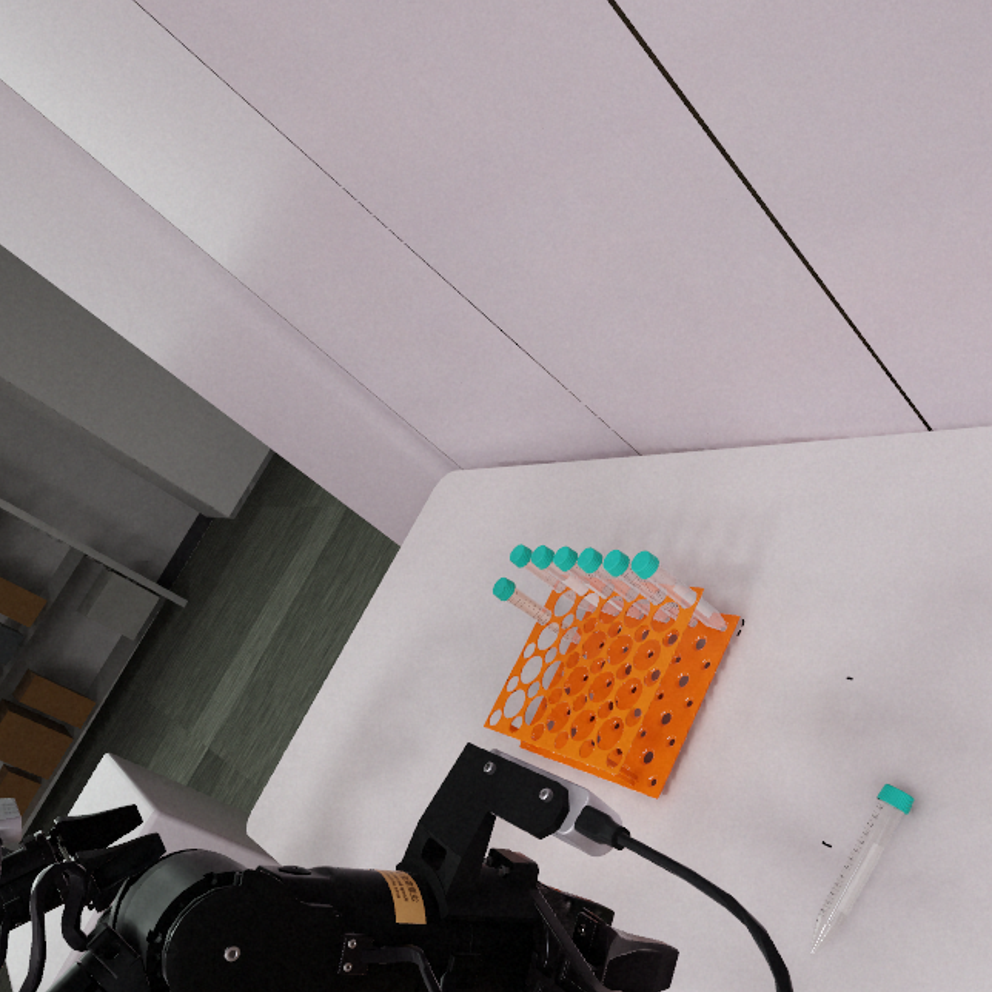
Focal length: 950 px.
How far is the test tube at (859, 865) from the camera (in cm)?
60.1
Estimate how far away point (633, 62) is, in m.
0.606
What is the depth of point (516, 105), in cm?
69.1
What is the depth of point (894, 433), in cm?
81.2
